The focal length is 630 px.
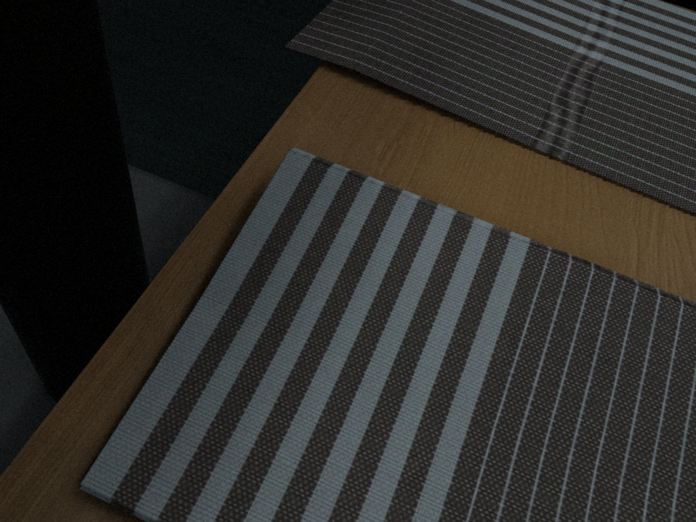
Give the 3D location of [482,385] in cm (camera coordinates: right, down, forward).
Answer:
(6.8, 6.3, 31.7)

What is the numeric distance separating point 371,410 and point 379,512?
4.7 centimetres

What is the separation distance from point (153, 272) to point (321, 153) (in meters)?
0.43

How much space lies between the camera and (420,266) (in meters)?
0.35

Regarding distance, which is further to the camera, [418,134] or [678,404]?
[418,134]

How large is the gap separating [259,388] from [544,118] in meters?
0.32

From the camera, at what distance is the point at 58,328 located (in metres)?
0.54

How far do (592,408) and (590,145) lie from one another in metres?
0.24

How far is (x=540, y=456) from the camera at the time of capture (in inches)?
11.89

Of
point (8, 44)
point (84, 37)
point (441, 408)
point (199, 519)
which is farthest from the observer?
point (84, 37)

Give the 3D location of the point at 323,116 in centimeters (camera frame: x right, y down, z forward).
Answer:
(-1.8, -10.7, 46.4)

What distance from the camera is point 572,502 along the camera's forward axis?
0.957ft

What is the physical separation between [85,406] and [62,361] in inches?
12.09

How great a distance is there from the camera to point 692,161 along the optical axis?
485 millimetres

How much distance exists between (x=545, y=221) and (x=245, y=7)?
143.8 centimetres

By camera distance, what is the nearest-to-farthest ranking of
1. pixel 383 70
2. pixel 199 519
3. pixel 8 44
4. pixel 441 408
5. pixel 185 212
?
pixel 199 519 < pixel 441 408 < pixel 8 44 < pixel 383 70 < pixel 185 212

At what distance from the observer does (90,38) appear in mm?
377

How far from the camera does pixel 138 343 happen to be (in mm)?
331

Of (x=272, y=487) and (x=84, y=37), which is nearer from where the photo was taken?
(x=272, y=487)

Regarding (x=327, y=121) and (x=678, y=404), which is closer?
(x=678, y=404)

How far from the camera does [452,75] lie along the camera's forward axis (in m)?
0.51

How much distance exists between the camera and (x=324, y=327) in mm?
327

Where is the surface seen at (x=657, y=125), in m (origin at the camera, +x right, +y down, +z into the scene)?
(0.251, -0.110, 0.508)
